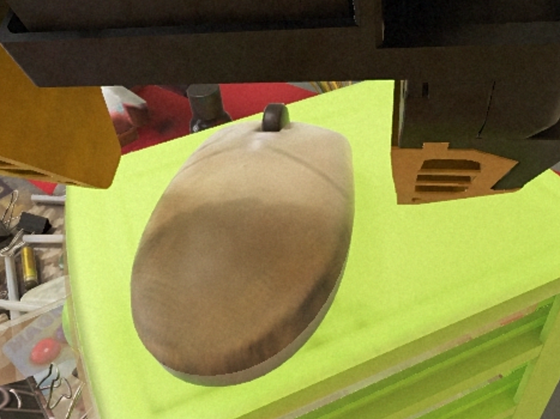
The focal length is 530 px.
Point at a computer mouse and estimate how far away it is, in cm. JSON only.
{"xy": [211, 315], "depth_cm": 12.9}
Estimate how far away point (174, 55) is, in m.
0.064
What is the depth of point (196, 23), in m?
0.061
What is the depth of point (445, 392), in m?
0.192
